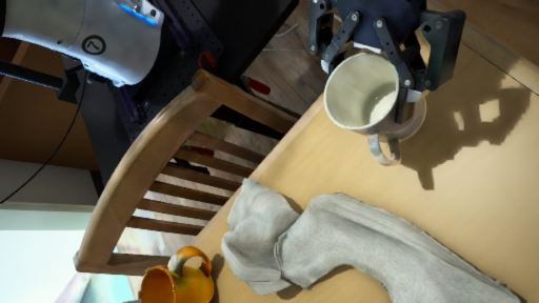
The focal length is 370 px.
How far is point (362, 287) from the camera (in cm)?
47.1
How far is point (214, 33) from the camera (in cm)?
70.5
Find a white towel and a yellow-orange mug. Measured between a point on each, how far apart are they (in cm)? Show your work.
White towel: at (254, 234), depth ≈ 51.7 cm
Yellow-orange mug: at (160, 283), depth ≈ 61.5 cm
Difference across the image ≈ 18.9 cm
Depth difference = 61.5 - 51.7 = 9.8 cm
Total distance = sqrt(difference across the image^2 + depth difference^2) = sqrt(18.9^2 + 9.8^2) = 21.3 cm
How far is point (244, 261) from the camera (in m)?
0.505
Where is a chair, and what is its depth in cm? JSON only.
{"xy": [144, 172], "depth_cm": 67.6}
